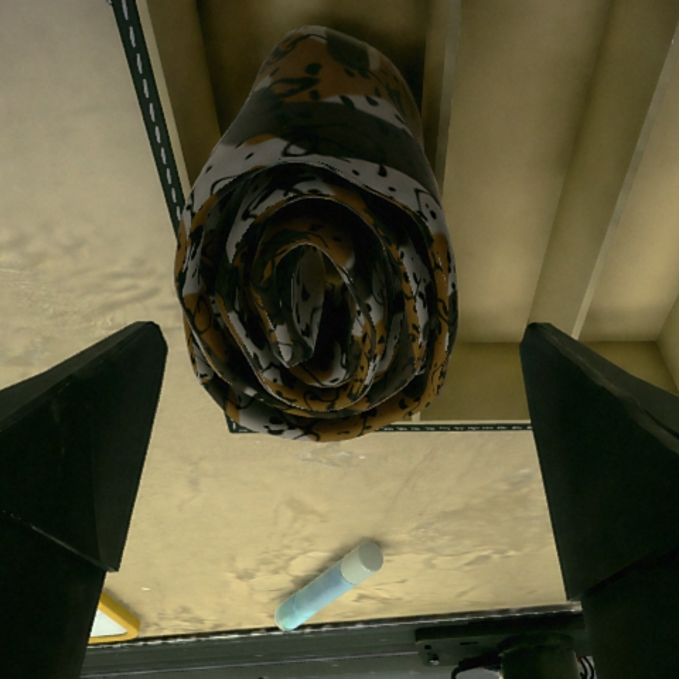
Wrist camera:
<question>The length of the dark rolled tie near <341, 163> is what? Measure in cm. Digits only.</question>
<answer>11.1</answer>
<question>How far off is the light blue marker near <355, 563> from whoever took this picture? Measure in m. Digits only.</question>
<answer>0.405</answer>
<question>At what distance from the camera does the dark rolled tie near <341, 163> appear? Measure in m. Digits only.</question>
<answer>0.122</answer>
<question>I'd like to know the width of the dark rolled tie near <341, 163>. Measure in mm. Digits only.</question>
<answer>62</answer>
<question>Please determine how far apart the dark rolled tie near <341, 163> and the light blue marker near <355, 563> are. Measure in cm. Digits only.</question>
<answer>33.7</answer>
